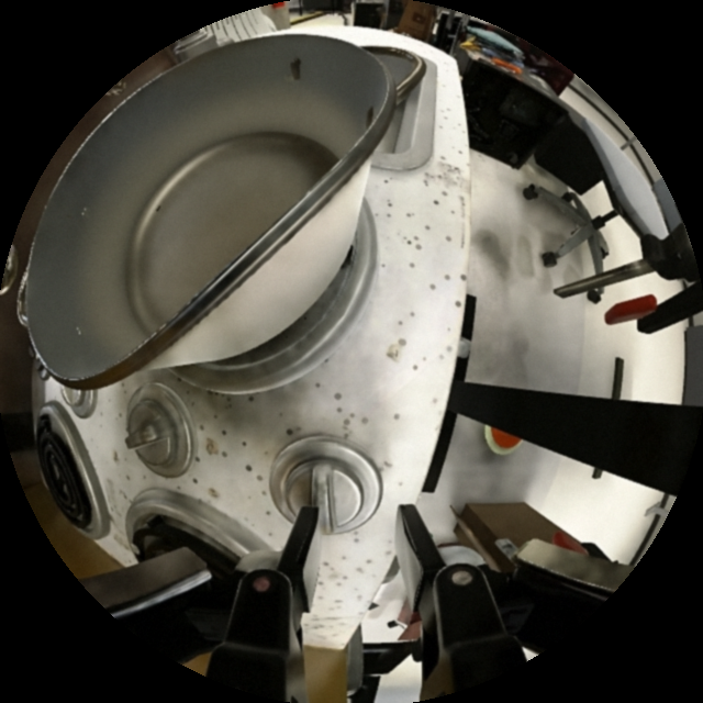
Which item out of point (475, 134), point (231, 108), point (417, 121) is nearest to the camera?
point (231, 108)

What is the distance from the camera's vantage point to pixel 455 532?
0.634 metres

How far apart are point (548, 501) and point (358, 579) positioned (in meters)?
1.130

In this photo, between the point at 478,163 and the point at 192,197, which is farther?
the point at 478,163

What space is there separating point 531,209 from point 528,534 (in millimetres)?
1210

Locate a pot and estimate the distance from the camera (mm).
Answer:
(154, 248), 87 mm

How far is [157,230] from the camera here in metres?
0.088

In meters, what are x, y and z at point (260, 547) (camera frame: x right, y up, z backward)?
(-0.048, -0.104, -0.095)

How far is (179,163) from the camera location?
3.18 inches

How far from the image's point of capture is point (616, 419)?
0.140 m

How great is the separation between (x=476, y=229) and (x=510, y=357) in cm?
45.8

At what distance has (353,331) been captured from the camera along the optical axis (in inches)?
4.23

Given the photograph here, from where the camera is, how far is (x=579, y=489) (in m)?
0.673

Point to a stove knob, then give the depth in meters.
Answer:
[345,497], 0.092 meters

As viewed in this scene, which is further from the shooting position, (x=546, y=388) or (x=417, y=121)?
(x=546, y=388)

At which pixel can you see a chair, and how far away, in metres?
[582,215], 0.576 metres

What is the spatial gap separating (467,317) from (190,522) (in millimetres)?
731

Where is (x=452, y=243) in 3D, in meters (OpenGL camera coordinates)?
(0.052, 0.056, -0.112)

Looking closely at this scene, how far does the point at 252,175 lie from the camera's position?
0.089m

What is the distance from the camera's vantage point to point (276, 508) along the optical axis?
0.102 m
